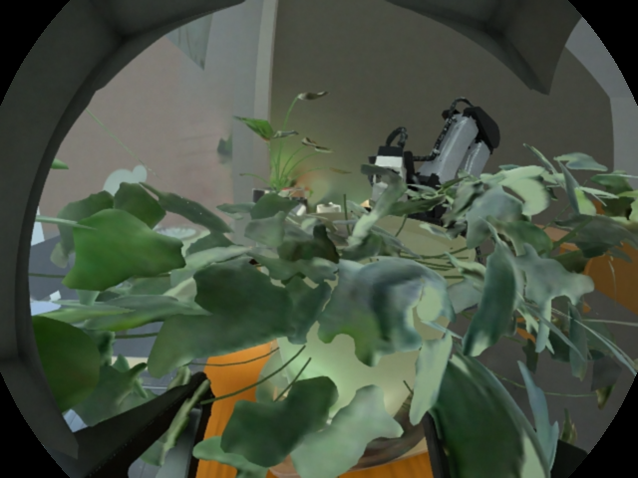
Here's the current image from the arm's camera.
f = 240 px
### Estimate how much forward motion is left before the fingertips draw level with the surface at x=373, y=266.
Roughly 0.7 cm.

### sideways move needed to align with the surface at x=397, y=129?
Probably 11.6 cm right.

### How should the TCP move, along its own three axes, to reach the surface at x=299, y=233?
The gripper should go 0.6 cm left, 5.9 cm up and 3.1 cm forward.

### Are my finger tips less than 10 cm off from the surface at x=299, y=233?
Yep

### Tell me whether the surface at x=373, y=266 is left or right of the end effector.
Should be right.

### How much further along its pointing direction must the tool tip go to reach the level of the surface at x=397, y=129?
The surface at x=397, y=129 is 27.6 cm ahead.

